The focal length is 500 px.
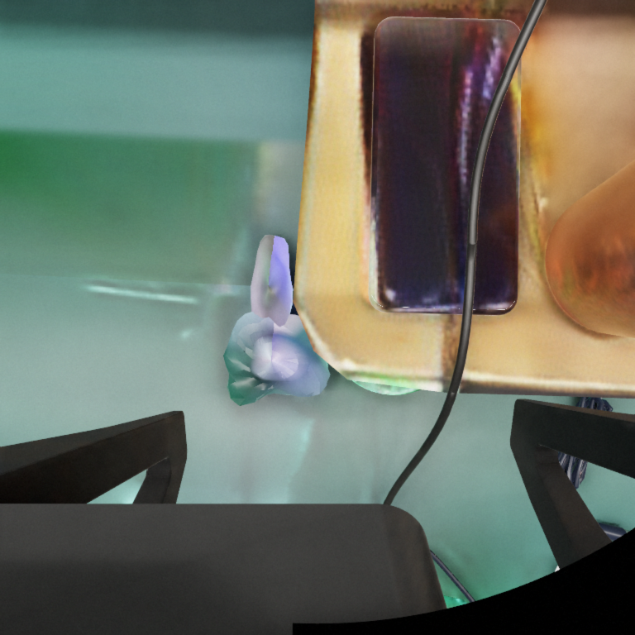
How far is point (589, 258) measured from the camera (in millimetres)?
195

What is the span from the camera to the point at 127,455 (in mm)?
98

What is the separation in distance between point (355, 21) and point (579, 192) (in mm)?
138

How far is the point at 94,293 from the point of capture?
319 millimetres

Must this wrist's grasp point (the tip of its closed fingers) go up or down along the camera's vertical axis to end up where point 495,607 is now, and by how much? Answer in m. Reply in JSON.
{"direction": "up", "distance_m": 0.021}

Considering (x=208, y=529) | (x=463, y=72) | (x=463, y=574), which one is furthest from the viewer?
(x=463, y=574)

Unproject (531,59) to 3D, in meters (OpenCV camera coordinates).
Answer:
(0.105, -0.127, 0.246)

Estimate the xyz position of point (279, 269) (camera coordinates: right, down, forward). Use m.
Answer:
(-0.021, -0.027, 0.286)

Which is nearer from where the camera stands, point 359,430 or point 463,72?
point 463,72

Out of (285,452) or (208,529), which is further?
(285,452)

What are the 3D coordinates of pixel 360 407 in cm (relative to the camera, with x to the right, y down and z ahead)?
(2.7, 5.7, 31.7)

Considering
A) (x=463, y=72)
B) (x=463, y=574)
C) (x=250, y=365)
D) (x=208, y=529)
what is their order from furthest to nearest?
(x=463, y=574) → (x=250, y=365) → (x=463, y=72) → (x=208, y=529)

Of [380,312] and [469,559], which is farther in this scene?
[469,559]

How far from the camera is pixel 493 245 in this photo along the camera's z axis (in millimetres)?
236

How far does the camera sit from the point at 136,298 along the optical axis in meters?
0.319

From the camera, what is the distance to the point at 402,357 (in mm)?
242

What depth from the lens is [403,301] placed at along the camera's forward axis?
9.26 inches

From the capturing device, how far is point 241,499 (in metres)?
0.316

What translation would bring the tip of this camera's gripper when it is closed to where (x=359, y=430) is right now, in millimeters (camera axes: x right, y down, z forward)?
(18, 41, 180)

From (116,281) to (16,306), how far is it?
66 millimetres

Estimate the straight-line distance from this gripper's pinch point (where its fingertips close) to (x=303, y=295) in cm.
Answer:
11.5

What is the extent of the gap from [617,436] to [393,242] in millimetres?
157

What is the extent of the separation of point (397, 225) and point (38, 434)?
0.257m

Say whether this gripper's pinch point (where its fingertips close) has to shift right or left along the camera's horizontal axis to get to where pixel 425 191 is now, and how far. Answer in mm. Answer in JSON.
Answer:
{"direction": "right", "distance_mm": 42}

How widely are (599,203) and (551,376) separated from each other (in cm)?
8.8

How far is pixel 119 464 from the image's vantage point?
0.094 metres

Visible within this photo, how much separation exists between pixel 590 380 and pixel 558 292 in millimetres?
48
